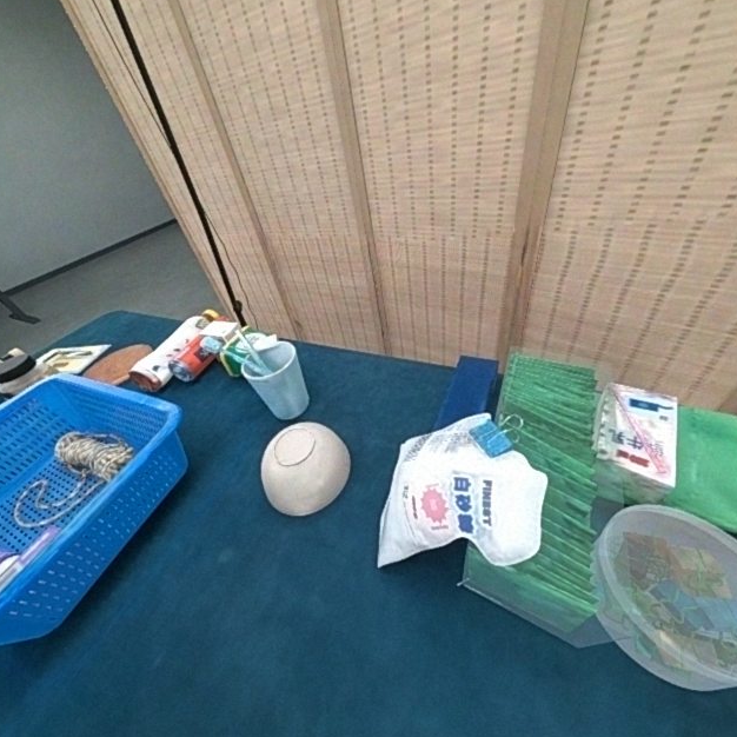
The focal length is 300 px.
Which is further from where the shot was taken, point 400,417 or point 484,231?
point 484,231

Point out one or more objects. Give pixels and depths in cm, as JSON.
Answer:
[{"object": "beige bowl", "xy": [312, 470], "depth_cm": 36.0}, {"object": "white packet", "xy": [433, 469], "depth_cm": 28.0}]

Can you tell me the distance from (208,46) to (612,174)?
114.8 centimetres

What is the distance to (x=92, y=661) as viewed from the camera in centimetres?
31.1

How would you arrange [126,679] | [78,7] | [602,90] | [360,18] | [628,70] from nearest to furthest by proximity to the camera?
[126,679], [628,70], [602,90], [360,18], [78,7]

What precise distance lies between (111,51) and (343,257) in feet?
3.377

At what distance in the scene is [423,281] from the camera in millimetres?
1015

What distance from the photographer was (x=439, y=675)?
0.872 feet

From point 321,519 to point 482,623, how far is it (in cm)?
18.1

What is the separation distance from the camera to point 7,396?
0.579 m

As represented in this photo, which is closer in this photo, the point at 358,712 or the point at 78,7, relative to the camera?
the point at 358,712

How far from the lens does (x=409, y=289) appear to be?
1069mm

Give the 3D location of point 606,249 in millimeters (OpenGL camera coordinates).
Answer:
(529, 272, -665)

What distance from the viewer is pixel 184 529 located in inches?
15.31

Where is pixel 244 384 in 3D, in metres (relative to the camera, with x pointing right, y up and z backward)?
(-0.234, -0.024, -0.568)

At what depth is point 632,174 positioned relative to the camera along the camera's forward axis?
565 mm

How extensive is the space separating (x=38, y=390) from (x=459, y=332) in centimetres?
104.6

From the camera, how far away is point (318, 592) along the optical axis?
0.319m
